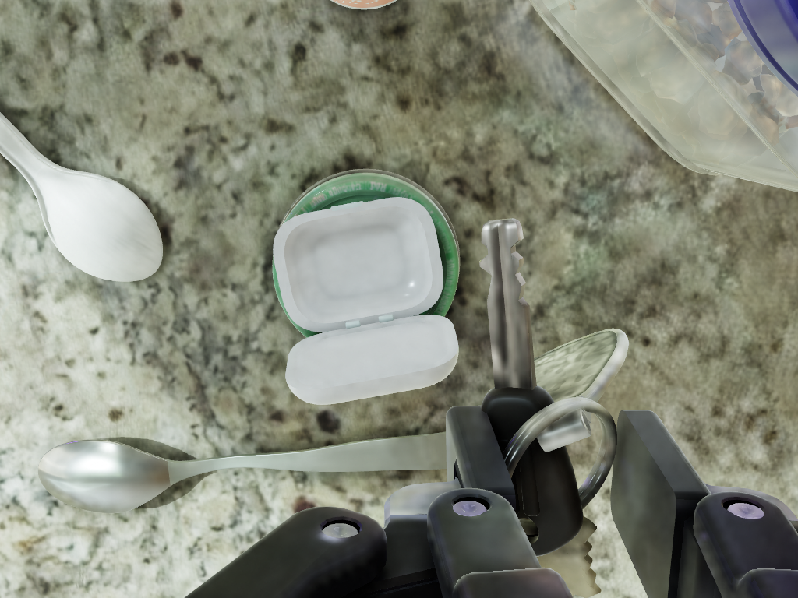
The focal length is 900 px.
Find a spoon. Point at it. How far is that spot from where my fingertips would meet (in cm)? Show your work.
Where the fingertips would meet: at (544, 460), depth ≈ 16.8 cm
Spoon: at (107, 240), depth ≈ 34.0 cm
Forward = object depth - fingertip depth = 34.0 - 16.8 = 17.2 cm
Right of the fingertips ≈ -13.8 cm
Down from the fingertips ≈ -5.2 cm
Distance = √(forward² + right² + down²) = √(17.2² + (-13.8)² + (-5.2)²) = 22.7 cm
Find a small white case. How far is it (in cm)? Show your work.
Location: (360, 255)
Opposite edges: (287, 313), (442, 285)
Apparent size = √((442 - 287)² + (313 - 285)²) = 158 px
Actual size ≈ 5.8 cm
Distance = focal length × actual size / apparent size = 900 × 5.8 / 158 = 33.0 cm
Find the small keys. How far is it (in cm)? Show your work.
Location: (547, 506)
Opposite edges: (481, 408), (603, 407)
Apparent size = √((603 - 481)² + (408 - 407)²) = 122 px
Actual size ≈ 2.2 cm
Distance = focal length × actual size / apparent size = 900 × 2.2 / 122 = 16.2 cm
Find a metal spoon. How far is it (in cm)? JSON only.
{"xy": [121, 471], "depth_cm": 35.7}
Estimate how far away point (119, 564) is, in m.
0.385
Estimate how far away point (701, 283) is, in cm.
36.2
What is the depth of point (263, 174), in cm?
34.9
